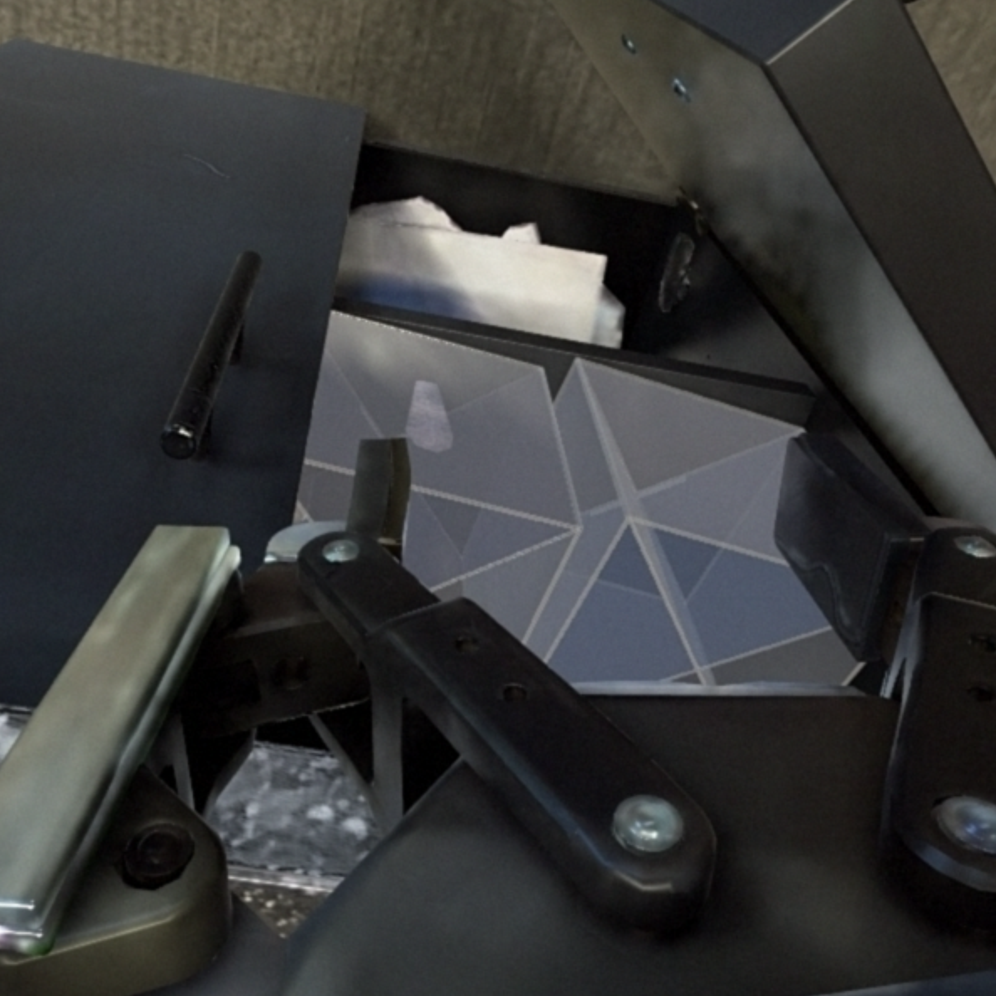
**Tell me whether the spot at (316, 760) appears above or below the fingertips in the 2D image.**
In the 2D image, the spot at (316, 760) is below the fingertips.

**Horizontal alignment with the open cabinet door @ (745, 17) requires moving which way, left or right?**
That's right.

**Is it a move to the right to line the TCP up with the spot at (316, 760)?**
No

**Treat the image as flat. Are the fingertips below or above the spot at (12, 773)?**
In the image, the fingertips are above the spot at (12, 773).

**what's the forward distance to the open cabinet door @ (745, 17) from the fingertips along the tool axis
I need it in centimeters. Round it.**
2 centimeters or so.

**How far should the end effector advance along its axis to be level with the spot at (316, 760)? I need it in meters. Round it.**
It's 0.01 meters.

